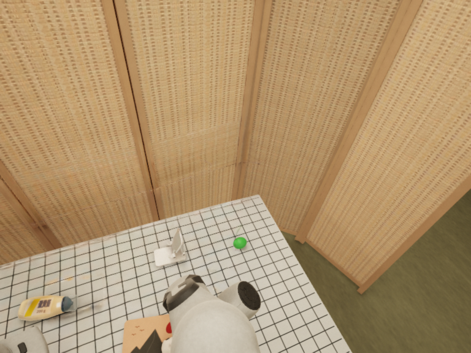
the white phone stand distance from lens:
98 cm
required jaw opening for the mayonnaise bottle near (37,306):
7 cm
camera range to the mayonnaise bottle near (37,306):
84 cm
